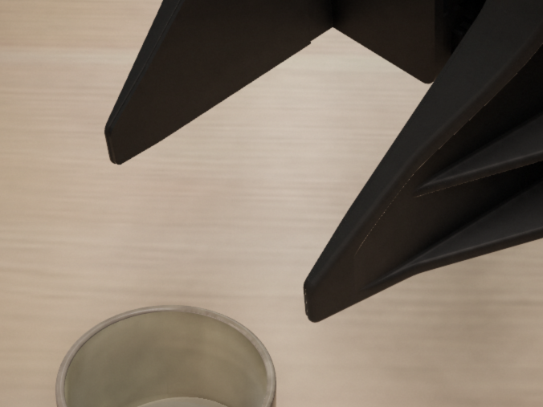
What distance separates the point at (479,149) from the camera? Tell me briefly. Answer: Roughly 33 cm.
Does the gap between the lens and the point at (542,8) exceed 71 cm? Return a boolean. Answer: False
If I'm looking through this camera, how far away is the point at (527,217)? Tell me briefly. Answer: Maybe 35 cm.
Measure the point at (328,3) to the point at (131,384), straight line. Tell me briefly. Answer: Roughly 12 cm.
